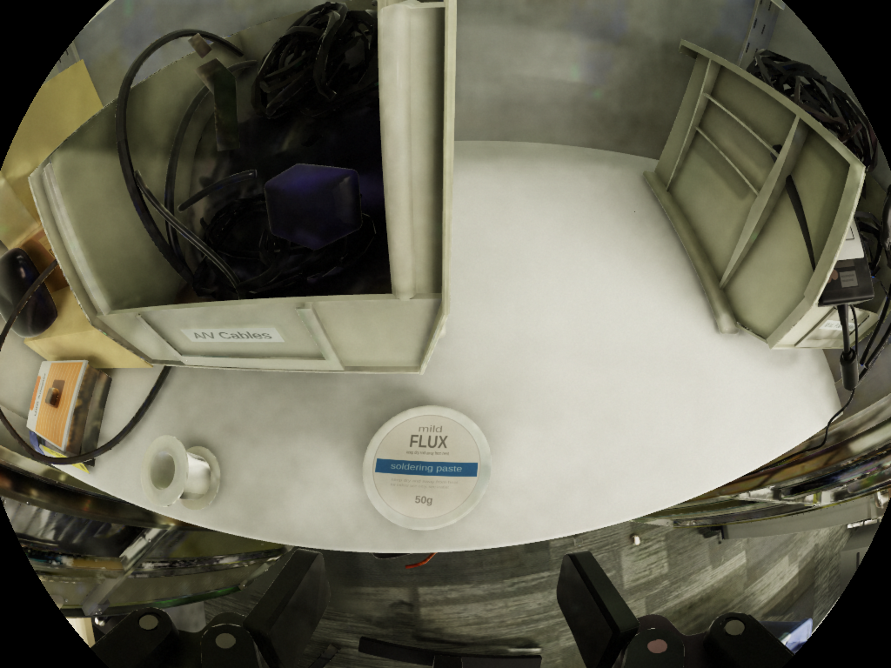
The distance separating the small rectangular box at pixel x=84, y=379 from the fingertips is 307 millimeters.
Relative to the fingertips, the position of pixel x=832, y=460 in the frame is higher.
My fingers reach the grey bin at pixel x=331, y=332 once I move 45 millimeters to the left, 74 millimeters up and 40 millimeters forward.
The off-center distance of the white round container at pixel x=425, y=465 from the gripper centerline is 8 millimeters to the left.
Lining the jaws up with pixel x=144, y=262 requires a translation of 184 millimeters to the left and 118 millimeters up.
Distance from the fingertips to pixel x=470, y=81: 385 millimeters.
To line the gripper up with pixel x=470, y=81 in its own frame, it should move 27 millimeters to the right and 338 millimeters up.
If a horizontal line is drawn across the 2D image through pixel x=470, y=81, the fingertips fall below it.
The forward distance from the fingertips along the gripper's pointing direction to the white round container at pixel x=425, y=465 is 49 millimeters.
